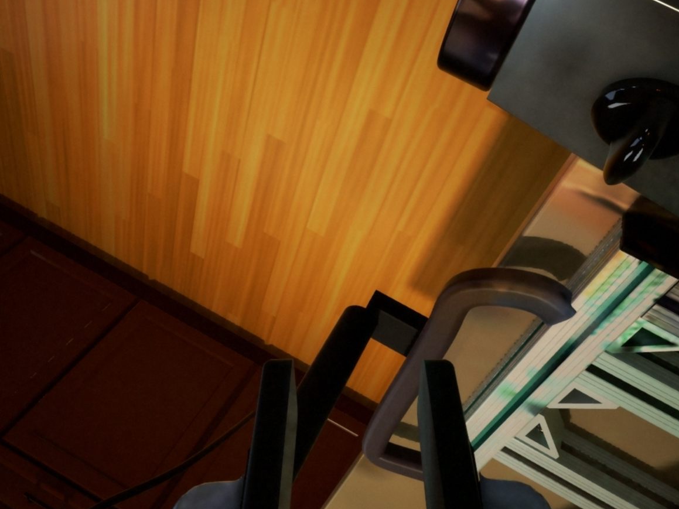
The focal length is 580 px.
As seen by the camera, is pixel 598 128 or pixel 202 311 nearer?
pixel 598 128

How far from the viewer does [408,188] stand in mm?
1401

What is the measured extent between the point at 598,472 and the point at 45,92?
1.766 meters

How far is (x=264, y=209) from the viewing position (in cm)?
163.7

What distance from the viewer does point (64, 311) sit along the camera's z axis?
1826 millimetres

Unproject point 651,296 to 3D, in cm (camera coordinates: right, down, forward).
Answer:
(18.7, 2.5, 34.7)

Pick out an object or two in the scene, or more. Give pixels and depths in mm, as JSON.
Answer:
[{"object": "stove knob", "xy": [642, 126], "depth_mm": 231}]

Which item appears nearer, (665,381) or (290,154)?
(665,381)

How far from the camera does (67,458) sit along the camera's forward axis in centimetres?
153.5

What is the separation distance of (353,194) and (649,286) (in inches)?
45.60

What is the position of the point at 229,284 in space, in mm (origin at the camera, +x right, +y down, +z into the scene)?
(-356, 97, 1899)

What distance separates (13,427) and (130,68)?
995 millimetres

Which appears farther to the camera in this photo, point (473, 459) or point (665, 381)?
point (665, 381)

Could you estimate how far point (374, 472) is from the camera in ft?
2.154

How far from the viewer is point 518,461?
0.486 metres

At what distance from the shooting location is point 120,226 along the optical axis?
1955 millimetres

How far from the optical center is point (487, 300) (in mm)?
395

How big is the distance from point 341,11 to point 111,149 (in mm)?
891
